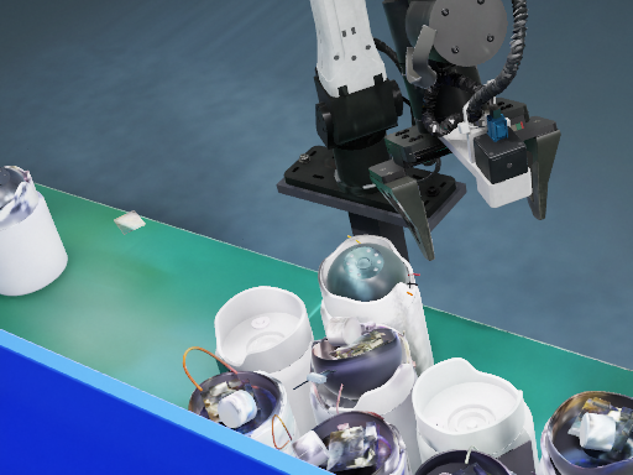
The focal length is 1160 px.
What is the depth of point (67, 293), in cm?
129.8
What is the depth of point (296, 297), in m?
1.03
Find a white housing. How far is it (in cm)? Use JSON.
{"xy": [406, 468], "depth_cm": 86.3}
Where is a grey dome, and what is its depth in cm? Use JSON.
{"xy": [354, 273], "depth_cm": 101.4}
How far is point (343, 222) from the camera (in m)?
2.58
